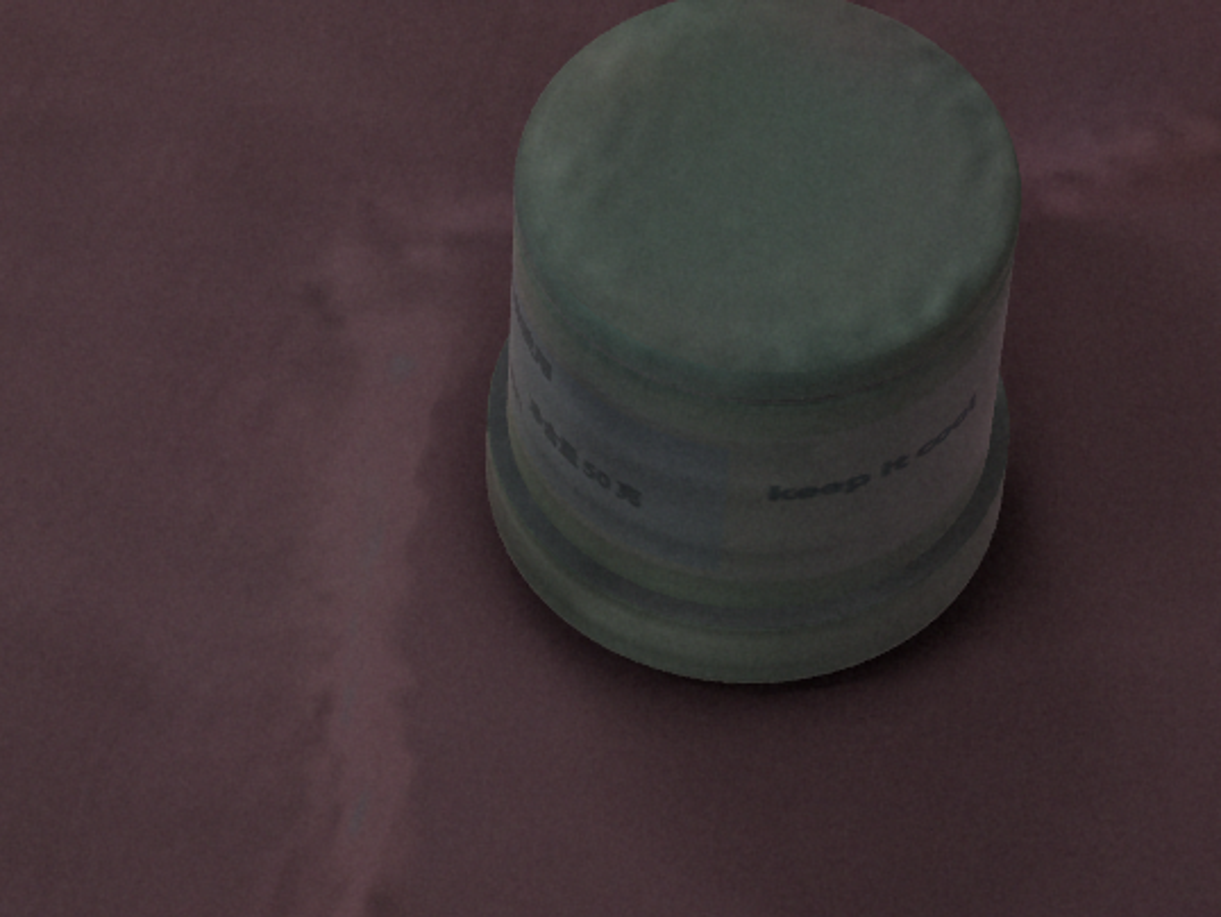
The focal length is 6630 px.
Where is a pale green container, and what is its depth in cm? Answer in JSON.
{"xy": [908, 511], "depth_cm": 65.7}
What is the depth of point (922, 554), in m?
0.67
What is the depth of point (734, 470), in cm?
64.4
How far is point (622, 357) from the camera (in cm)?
63.6
